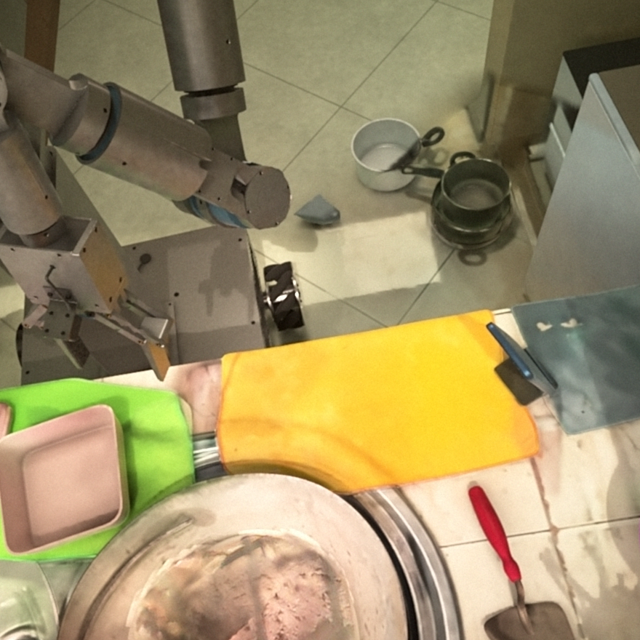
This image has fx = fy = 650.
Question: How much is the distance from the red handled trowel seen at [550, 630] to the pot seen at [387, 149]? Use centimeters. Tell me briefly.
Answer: Just about 163.7 centimetres.

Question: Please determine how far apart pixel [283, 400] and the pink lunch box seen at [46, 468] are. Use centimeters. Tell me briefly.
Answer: They're about 29.3 centimetres apart.

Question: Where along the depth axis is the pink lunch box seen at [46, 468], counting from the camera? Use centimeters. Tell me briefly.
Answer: That's 77.8 centimetres.

